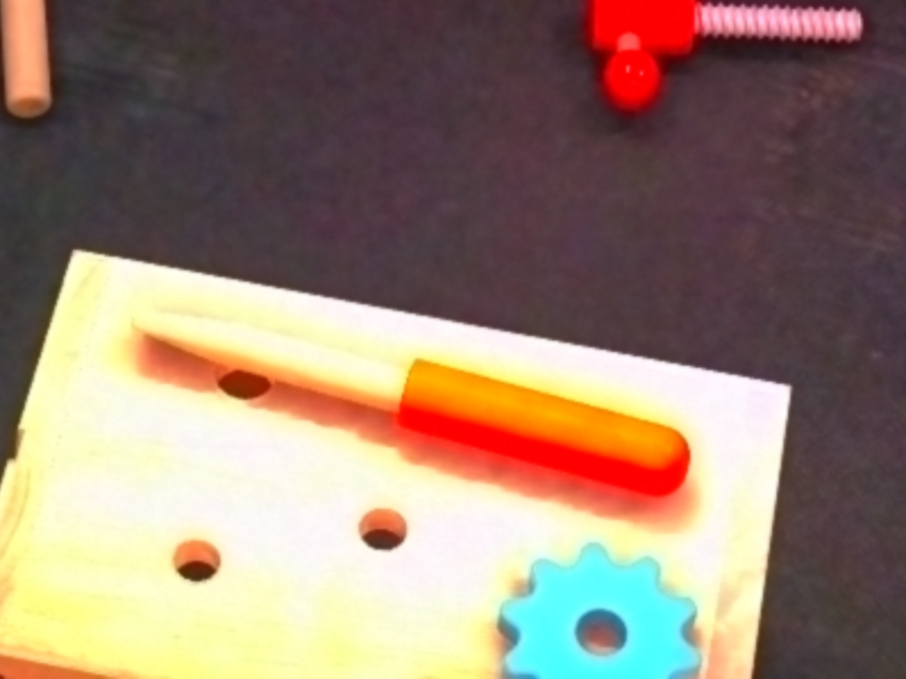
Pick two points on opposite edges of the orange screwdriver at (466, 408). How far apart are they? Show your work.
True size ≈ 15.7 cm
Endpoints: (132, 318), (687, 469)
Size in pixels = sqrt((687 - 132)^2 + (469 - 318)^2) = 575 px
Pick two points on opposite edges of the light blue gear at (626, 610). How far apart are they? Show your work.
True size ≈ 5.2 cm
Endpoints: (500, 610), (696, 610)
Size in pixels = 696 - 500 = 196 px
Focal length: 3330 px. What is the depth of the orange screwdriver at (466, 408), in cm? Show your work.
Distance = focal length * true size / size in pixels = 3330 * 15.7 / 575 = 90.9 cm
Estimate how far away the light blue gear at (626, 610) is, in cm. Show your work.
Distance = focal length * true size / size in pixels = 3330 * 5.2 / 196 = 88.3 cm
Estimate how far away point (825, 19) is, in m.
1.156
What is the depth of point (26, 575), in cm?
87.4
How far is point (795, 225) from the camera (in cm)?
112.2
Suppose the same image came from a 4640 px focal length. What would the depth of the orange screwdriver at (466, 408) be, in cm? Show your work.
Distance = focal length * true size / size in pixels = 4640 * 15.7 / 575 = 126.7 cm
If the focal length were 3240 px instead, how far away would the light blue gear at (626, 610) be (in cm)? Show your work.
Distance = focal length * true size / size in pixels = 3240 * 5.2 / 196 = 86.0 cm
